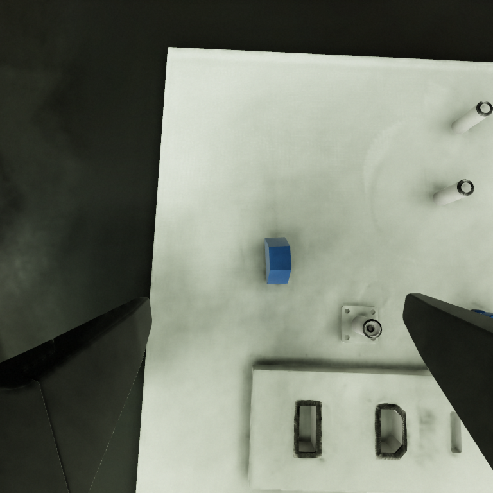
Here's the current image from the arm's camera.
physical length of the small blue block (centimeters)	2.1
